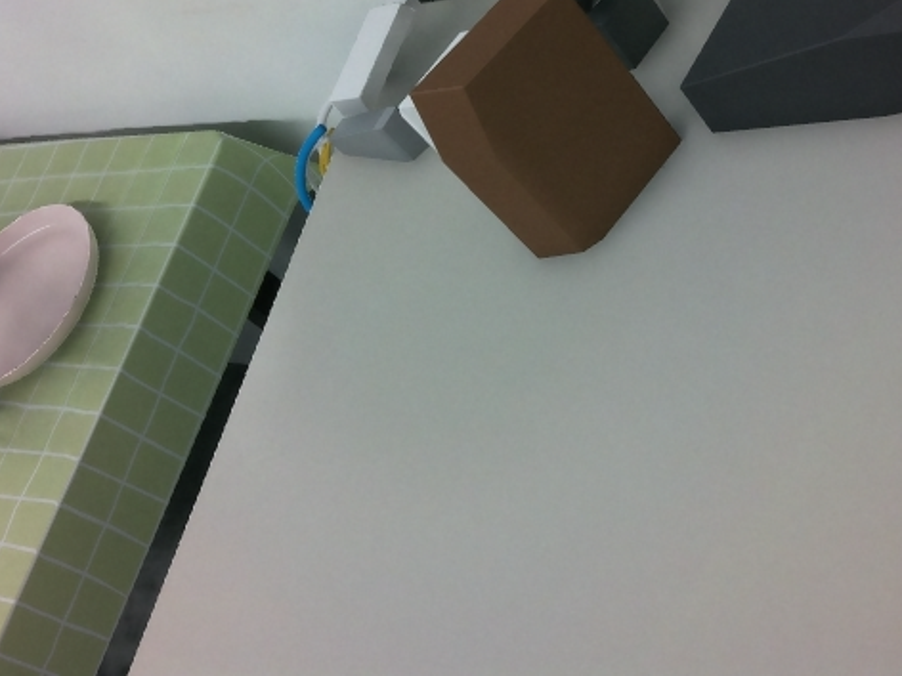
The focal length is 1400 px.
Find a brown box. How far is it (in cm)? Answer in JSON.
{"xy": [560, 163], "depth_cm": 76.2}
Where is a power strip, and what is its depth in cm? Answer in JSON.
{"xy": [365, 134], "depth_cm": 92.4}
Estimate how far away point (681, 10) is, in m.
0.86
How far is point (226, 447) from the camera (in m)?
0.90
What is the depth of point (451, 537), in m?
0.76
